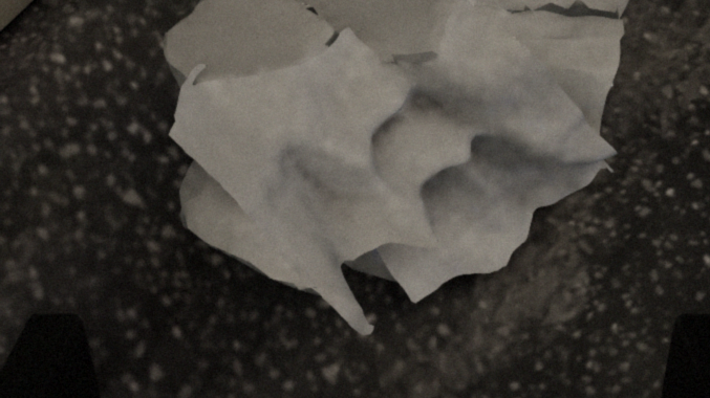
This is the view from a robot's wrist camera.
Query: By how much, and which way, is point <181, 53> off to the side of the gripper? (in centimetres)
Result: left 3.5 cm
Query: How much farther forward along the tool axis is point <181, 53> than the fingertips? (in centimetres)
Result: approximately 3.2 cm
